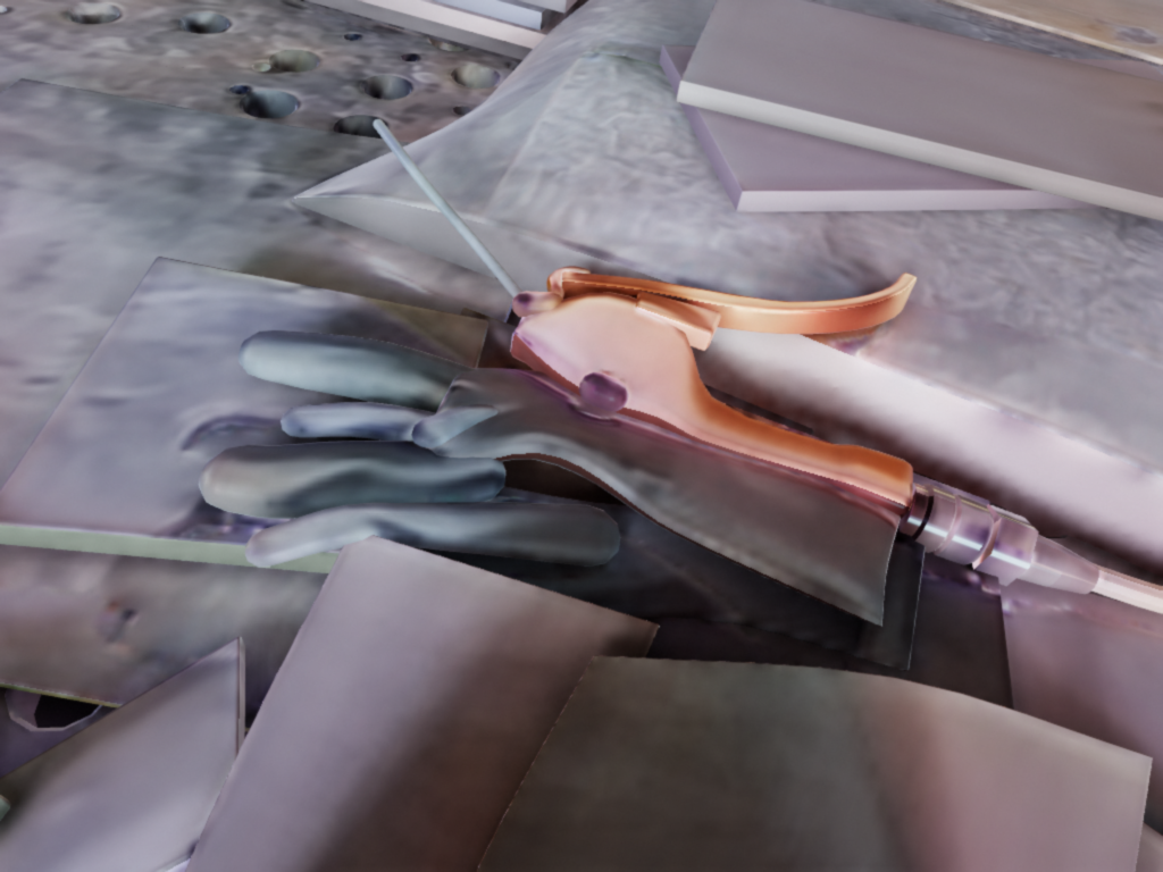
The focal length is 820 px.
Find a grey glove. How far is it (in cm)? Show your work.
Pixel: (775, 531)
Opposite edges: (268, 445), (924, 550)
Size in the image = sqrt((924 - 268)^2 + (550 - 445)^2) = 664 px
Real size ≈ 19.4 cm
Distance = focal length * real size / size in the image = 820 * 19.4 / 664 = 24.0 cm
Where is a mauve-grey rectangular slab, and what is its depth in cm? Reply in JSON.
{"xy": [753, 172], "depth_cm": 31.9}
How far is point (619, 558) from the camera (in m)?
0.23
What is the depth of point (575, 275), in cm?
27.9
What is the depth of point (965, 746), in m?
0.19
